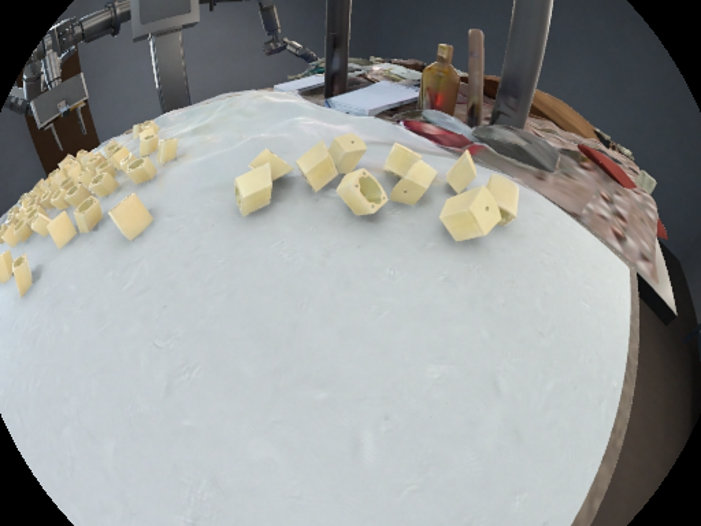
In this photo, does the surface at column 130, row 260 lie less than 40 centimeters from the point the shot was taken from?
yep

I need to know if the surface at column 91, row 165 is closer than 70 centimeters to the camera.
yep

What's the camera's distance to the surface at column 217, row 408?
Estimated at 11.9 centimeters.

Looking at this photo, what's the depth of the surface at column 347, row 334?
15.9 centimeters from the camera.

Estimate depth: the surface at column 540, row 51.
It's roughly 26.5 centimeters from the lens.

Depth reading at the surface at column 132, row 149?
It's about 41.0 centimeters away.

